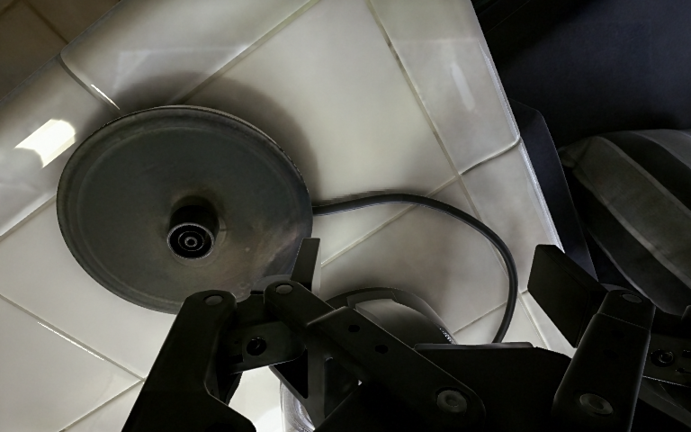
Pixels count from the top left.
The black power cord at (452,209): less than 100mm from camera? no
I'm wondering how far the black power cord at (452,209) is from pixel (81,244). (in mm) Around 248mm.
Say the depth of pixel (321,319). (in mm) The depth is 94mm.
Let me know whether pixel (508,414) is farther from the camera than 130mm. no
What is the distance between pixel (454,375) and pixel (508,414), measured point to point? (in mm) Just about 13mm.
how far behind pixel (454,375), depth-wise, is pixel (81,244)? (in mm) The gap is 154mm.
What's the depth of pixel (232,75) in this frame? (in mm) I'd say 231mm.
